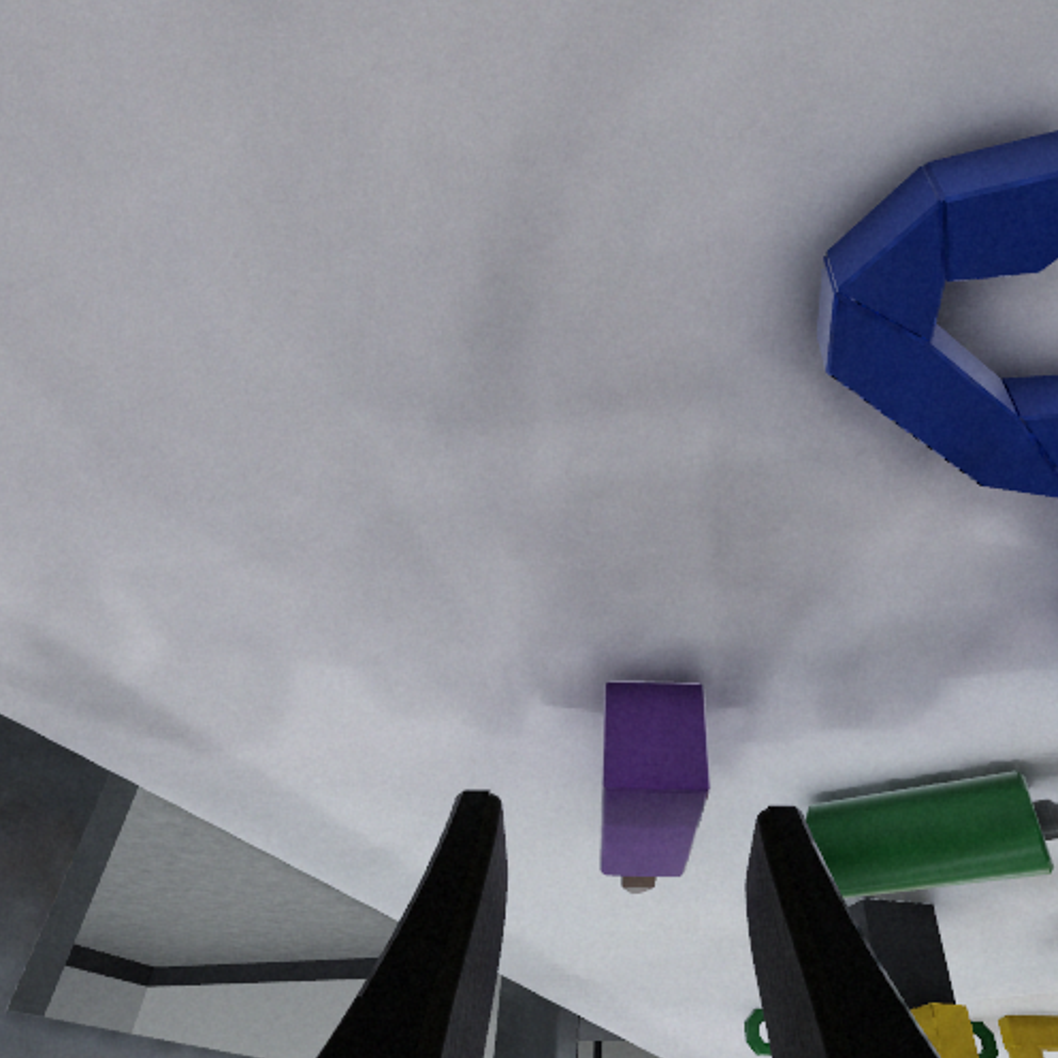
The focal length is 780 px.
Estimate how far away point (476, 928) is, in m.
0.099
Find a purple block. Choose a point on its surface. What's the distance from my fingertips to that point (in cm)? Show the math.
Where the fingertips would meet: at (629, 838), depth ≈ 12.3 cm
Purple block: at (636, 754), depth ≈ 11.7 cm
Ahead = object depth - fingertip depth = 11.7 - 12.3 = -0.6 cm
Right of the fingertips ≈ 0.1 cm
Down from the fingertips ≈ -1.5 cm
Straight-line distance = √(ahead² + right² + down²) = √((-0.6)² + 0.1² + (-1.5)²) = 1.6 cm
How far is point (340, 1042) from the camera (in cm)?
8.3
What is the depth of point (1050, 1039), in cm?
36.2
